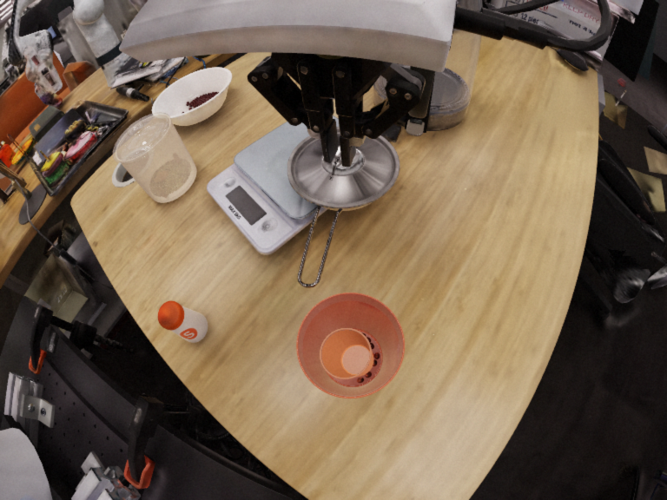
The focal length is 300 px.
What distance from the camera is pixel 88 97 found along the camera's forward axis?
33.20 inches

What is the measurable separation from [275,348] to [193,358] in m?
0.093

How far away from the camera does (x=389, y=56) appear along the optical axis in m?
0.077

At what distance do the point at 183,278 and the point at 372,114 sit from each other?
10.72 inches

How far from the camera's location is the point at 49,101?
32.50 inches

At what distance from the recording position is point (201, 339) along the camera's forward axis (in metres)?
0.291

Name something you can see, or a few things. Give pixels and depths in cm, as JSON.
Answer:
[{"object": "white bowl", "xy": [198, 82], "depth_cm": 49.1}, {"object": "silver pan", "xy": [333, 226], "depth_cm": 28.1}, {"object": "translucent container", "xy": [162, 184], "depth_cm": 35.0}]

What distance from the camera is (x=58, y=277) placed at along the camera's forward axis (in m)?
1.007

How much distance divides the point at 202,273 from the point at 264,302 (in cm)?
8.7

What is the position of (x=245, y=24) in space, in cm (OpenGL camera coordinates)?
(-2.7, 7.0, -7.3)

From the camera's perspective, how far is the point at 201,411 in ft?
0.998

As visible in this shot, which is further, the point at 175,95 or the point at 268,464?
the point at 175,95

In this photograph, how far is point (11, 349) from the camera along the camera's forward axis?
0.297 meters

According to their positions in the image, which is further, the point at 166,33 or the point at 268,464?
the point at 268,464

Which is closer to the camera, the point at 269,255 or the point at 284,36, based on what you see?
the point at 284,36

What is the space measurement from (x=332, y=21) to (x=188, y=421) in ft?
1.270

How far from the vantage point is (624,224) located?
1.969ft

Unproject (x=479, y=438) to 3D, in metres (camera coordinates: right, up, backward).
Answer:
(0.137, -0.177, -0.222)
